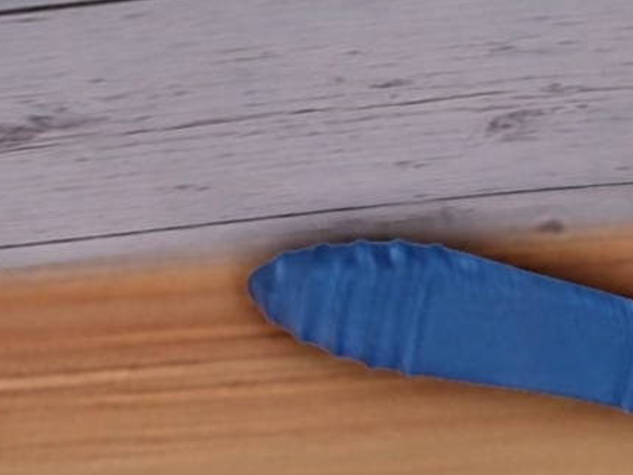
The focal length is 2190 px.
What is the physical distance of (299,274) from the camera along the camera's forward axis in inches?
14.83

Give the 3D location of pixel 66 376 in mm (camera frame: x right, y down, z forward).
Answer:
(-43, 24, 390)

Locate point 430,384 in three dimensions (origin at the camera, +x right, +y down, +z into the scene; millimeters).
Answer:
(20, 26, 382)

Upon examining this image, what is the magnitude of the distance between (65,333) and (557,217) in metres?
0.089

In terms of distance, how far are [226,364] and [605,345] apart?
68 millimetres

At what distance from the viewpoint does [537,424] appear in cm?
37.8

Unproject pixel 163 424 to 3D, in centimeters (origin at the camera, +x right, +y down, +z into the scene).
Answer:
(-2.6, 3.2, 38.5)

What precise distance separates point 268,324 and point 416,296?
0.032 meters

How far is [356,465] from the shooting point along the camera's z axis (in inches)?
14.94

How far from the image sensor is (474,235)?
0.388m

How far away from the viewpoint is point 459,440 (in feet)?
1.242

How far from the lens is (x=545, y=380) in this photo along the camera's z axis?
0.364m

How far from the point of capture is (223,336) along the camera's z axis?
15.28 inches

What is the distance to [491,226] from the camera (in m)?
0.388

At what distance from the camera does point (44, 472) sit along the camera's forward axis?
1.265 ft

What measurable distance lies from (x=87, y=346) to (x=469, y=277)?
0.070 m
